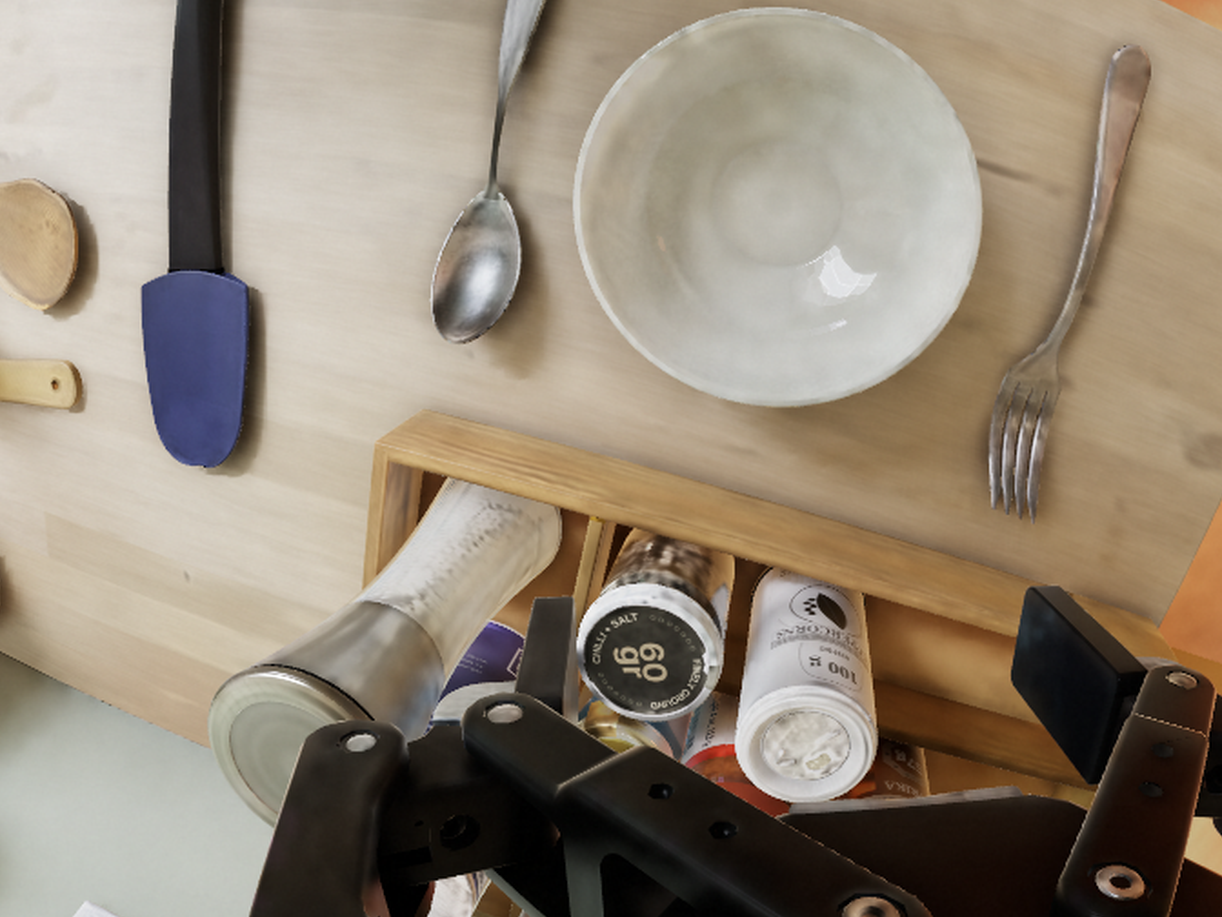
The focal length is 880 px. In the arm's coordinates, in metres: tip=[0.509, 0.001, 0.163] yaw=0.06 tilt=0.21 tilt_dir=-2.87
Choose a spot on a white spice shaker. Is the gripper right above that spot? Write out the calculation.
White spice shaker: at (822, 695)
Spot straight below the gripper: (800, 406)
Gap right in the image ≈ 0.013 m
Gap up in the image ≈ -0.080 m
Image right, in the arm's axes = (cos(yaw), sin(yaw)) = (cos(0.06), sin(0.06)) = (0.998, 0.060)
Image up, in the arm's axes = (-sin(yaw), cos(yaw)) = (-0.060, 0.998)
Move = gap right × image right + gap up × image up = 0.013 × (0.998, 0.060) + (-0.080) × (-0.060, 0.998) = (0.018, -0.079) m
Goal = tip + move = (0.509, 0.001) + (0.018, -0.079) = (0.527, -0.078) m
Distance to move = √(0.018² + (-0.079)²) = 0.081 m
Lined up (within 0.02 m)? 0.081 ≥ 0.02, so no
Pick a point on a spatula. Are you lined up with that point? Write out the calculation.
Spatula: at (193, 337)
Spot straight below the gripper: (800, 406)
Gap right in the image ≈ -0.289 m
Gap up in the image ≈ 0.023 m
Image right, in the arm's axes = (cos(yaw), sin(yaw)) = (cos(0.06), sin(0.06)) = (0.998, 0.060)
Image up, in the arm's axes = (-sin(yaw), cos(yaw)) = (-0.060, 0.998)
Move = gap right × image right + gap up × image up = -0.289 × (0.998, 0.060) + 0.023 × (-0.060, 0.998) = (-0.290, 0.006) m
Goal = tip + move = (0.509, 0.001) + (-0.290, 0.006) = (0.219, 0.007) m
Distance to move = √((-0.290)² + 0.006²) = 0.290 m
Lined up (within 0.02 m)? 0.290 ≥ 0.02, so no
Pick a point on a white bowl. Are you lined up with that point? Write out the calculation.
White bowl: at (721, 219)
Spot straight below the gripper: (800, 406)
Gap right in the image ≈ -0.034 m
Gap up in the image ≈ 0.065 m
Image right, in the arm's axes = (cos(yaw), sin(yaw)) = (cos(0.06), sin(0.06)) = (0.998, 0.060)
Image up, in the arm's axes = (-sin(yaw), cos(yaw)) = (-0.060, 0.998)
Move = gap right × image right + gap up × image up = -0.034 × (0.998, 0.060) + 0.065 × (-0.060, 0.998) = (-0.038, 0.063) m
Goal = tip + move = (0.509, 0.001) + (-0.038, 0.063) = (0.471, 0.064) m
Distance to move = √((-0.038)² + 0.063²) = 0.074 m
Lined up (within 0.02 m)? 0.074 ≥ 0.02, so no
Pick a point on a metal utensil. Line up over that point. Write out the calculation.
Metal utensil: at (1115, 148)
Spot straight below the gripper: (800, 406)
Gap right in the image ≈ 0.126 m
Gap up in the image ≈ 0.109 m
Image right, in the arm's axes = (cos(yaw), sin(yaw)) = (cos(0.06), sin(0.06)) = (0.998, 0.060)
Image up, in the arm's axes = (-sin(yaw), cos(yaw)) = (-0.060, 0.998)
Move = gap right × image right + gap up × image up = 0.126 × (0.998, 0.060) + 0.109 × (-0.060, 0.998) = (0.119, 0.116) m
Goal = tip + move = (0.509, 0.001) + (0.119, 0.116) = (0.628, 0.117) m
Distance to move = √(0.119² + 0.116²) = 0.166 m
Already lined up (within 0.02 m)? 0.166 ≥ 0.02, so no
